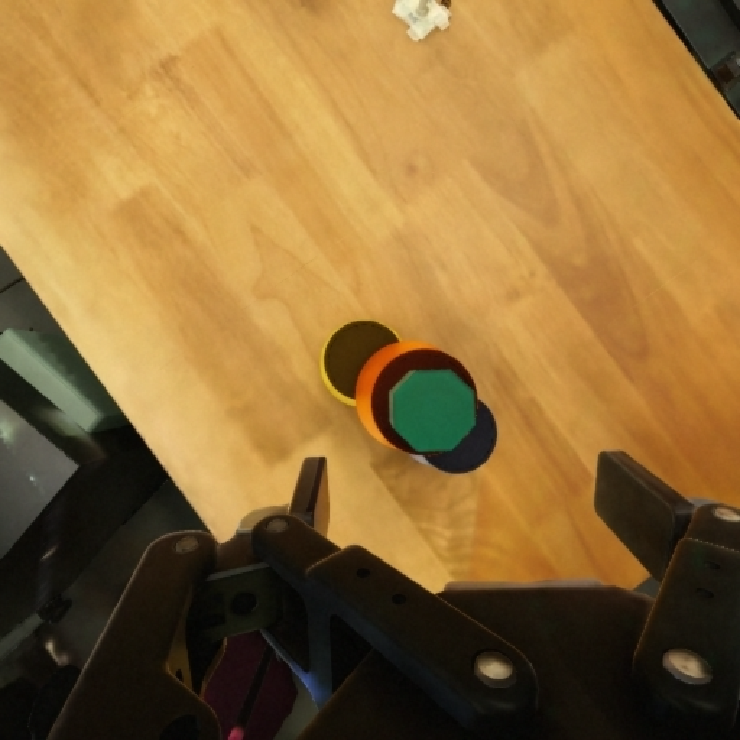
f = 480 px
Report the horizontal and vertical correction that brings the gripper in line with the yellow cup at (356,341).
=> 38 millimetres left, 8 millimetres up
Is the surface at (730,331) on the left or right of the gripper as seen in the photo?
=> right
How much further along its pointing direction must the tool tip go to reach the level of the green octagonal block?
=> approximately 57 millimetres
